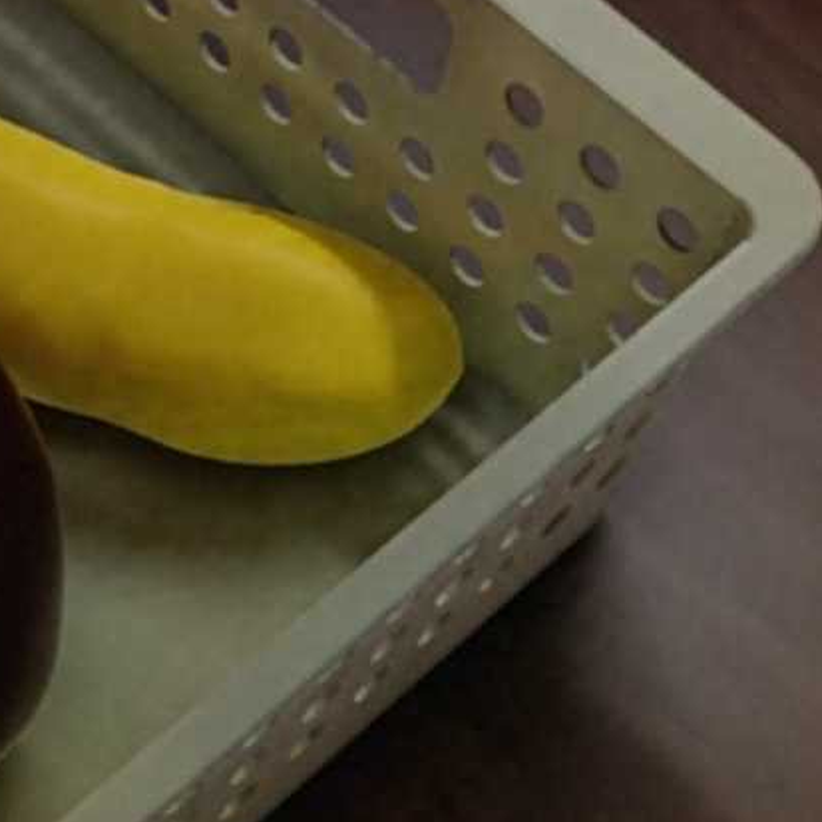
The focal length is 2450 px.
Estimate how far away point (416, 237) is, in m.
0.44
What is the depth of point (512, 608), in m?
0.43
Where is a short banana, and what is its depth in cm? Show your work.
Location: (341, 343)
Endpoints: (86, 415), (163, 185)
Span in pixels = sqrt((163 - 86)**2 + (415 - 185)**2) = 243 px
Physical span ~ 4.2 cm
Distance = focal length * physical span / span in pixels = 2450 * 4.2 / 243 = 42.3 cm
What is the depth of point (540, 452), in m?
0.35
